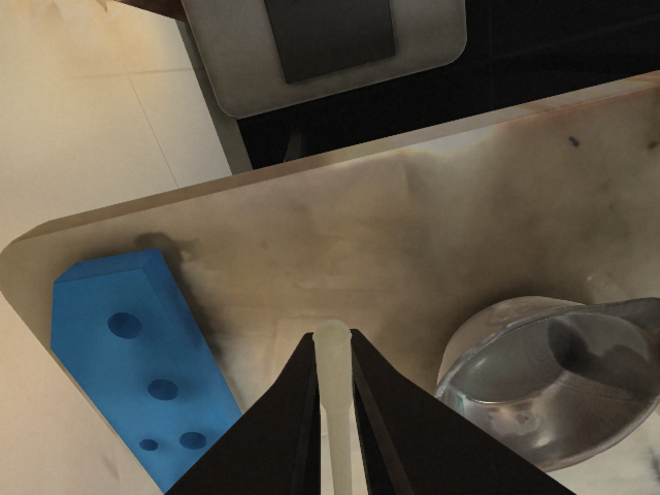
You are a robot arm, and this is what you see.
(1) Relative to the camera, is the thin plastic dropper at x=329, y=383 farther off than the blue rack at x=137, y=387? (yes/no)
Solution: no
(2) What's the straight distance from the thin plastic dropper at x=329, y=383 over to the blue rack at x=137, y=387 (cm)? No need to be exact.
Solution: ~9 cm
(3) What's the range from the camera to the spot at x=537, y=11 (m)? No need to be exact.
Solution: ~0.80 m
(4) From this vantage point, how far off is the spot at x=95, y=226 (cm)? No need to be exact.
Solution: ~13 cm
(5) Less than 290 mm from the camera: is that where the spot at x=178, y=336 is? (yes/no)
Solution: yes
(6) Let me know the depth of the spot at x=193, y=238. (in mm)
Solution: ~132 mm
